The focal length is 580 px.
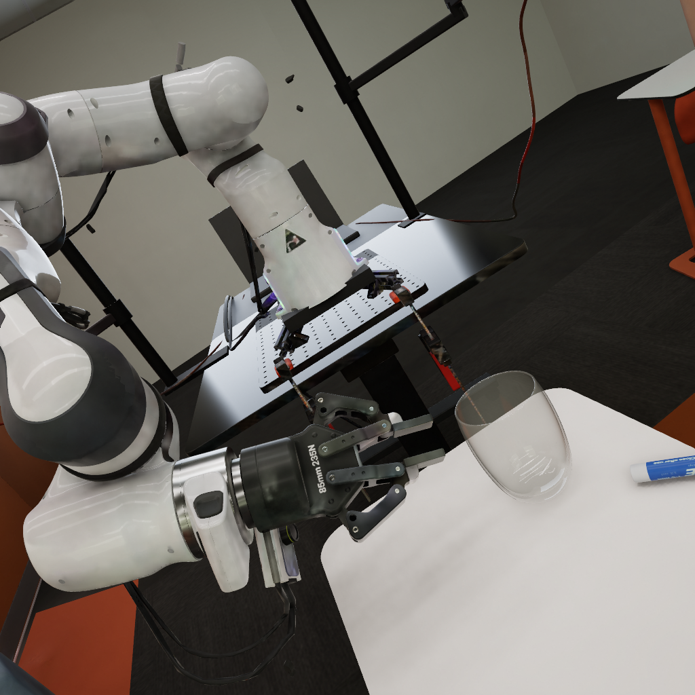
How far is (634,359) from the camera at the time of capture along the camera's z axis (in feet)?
5.681

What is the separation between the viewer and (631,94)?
5.831 ft

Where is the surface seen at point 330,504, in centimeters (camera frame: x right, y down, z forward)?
(-1.4, 13.4, 49.2)

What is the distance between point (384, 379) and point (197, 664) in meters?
1.179

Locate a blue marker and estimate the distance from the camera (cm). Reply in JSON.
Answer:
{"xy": [639, 471], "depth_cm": 51.0}

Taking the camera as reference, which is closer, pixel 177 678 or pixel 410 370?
pixel 177 678

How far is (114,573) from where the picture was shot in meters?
0.467

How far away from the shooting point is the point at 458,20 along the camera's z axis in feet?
3.500

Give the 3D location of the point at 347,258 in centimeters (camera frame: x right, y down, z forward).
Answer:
(-0.1, -15.2, 98.0)

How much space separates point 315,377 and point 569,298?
1711 mm

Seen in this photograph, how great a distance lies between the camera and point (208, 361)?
1247 millimetres

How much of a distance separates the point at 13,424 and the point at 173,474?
0.412 feet

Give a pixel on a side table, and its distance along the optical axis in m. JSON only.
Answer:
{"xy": [668, 81], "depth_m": 1.677}

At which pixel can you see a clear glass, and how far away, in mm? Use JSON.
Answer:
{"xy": [496, 427], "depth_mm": 507}

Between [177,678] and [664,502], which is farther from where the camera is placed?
[177,678]

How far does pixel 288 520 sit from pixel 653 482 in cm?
32.3

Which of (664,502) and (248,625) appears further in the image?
(248,625)

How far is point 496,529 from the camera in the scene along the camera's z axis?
564 mm

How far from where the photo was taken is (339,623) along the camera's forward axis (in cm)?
146.6

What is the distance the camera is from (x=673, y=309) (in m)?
1.837
